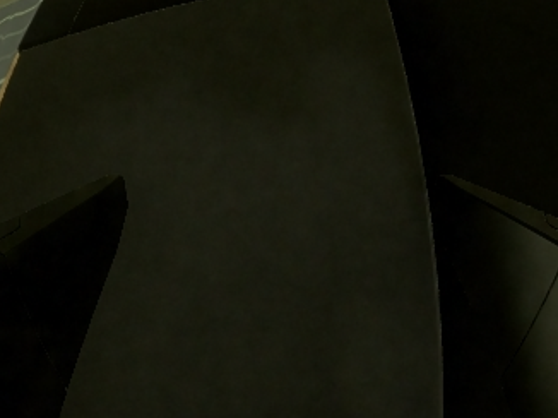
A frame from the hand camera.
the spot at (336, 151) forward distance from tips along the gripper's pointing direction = 0.037 m
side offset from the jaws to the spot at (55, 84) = 0.120 m left
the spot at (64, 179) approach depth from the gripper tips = 0.058 m
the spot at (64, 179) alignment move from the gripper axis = 0.096 m left, 0.025 m down
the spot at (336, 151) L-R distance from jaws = 0.021 m right
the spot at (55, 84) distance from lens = 0.203 m
